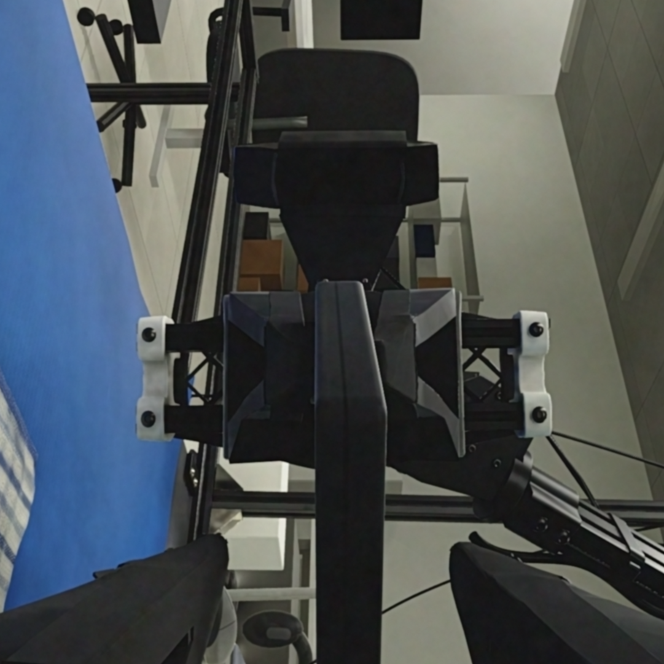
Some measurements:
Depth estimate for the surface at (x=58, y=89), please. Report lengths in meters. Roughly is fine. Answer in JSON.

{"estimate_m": 0.45}

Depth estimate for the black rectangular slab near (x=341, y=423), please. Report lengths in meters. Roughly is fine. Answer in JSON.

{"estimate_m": 0.16}

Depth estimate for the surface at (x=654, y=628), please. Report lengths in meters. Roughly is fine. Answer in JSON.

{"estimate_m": 0.11}

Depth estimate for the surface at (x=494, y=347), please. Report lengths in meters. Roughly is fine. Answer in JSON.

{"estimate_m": 0.31}

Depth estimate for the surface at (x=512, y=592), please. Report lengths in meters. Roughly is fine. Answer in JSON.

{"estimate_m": 0.13}

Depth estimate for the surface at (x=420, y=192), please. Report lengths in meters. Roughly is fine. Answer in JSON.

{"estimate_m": 0.38}

